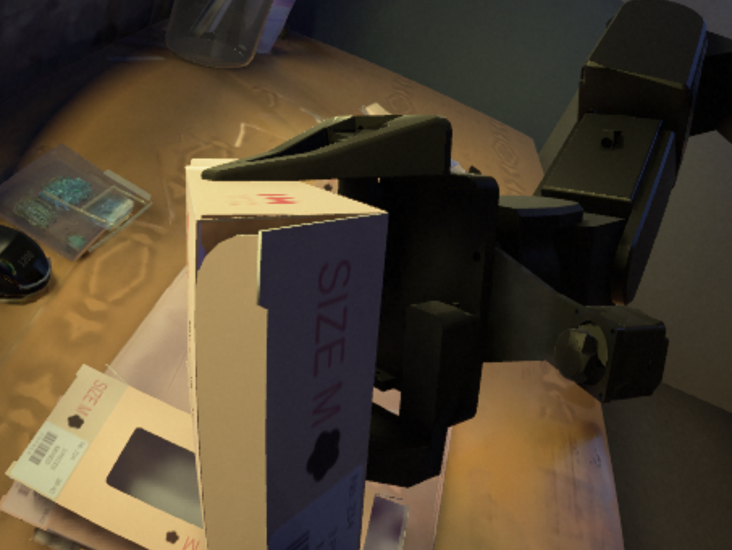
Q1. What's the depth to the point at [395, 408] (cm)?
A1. 53.3

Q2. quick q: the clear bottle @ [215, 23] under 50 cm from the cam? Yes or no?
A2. no

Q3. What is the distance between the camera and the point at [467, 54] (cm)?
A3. 159.8

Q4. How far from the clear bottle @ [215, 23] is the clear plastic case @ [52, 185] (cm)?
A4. 50.1

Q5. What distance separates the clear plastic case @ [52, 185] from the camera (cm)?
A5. 55.1

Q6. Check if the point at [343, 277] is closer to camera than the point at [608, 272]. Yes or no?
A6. yes

